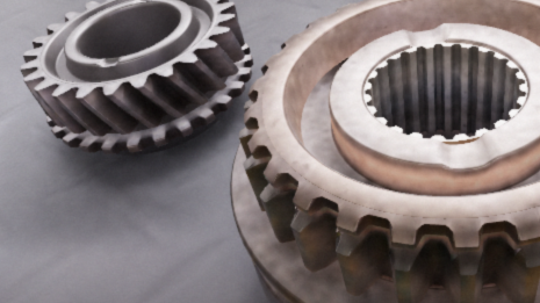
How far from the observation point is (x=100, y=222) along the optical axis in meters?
0.16

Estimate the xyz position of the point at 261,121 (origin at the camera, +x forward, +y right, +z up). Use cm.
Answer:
(9.5, -0.1, 0.5)

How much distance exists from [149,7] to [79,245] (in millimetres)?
81

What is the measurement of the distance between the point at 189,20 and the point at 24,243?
7.9 cm

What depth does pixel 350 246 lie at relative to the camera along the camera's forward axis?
77 mm

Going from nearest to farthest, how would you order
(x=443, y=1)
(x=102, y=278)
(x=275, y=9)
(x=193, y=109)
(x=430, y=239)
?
(x=430, y=239) < (x=443, y=1) < (x=102, y=278) < (x=193, y=109) < (x=275, y=9)

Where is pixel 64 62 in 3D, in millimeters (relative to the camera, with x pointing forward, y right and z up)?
(180, -63, 28)

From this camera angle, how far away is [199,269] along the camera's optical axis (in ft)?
0.46

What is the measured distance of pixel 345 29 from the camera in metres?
0.11

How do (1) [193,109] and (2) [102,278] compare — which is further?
(1) [193,109]

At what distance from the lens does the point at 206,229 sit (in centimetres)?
14.9

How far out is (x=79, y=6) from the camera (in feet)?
0.89

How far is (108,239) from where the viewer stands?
0.15m

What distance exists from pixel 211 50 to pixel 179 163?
35 millimetres

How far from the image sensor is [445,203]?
0.07 meters

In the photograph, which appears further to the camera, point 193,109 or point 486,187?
point 193,109

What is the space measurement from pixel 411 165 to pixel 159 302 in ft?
0.26

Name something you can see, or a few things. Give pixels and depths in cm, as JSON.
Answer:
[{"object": "loose grey helical gear", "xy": [188, 44], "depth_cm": 17.1}, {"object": "synchronizer hub", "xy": [532, 138], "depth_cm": 8.0}]
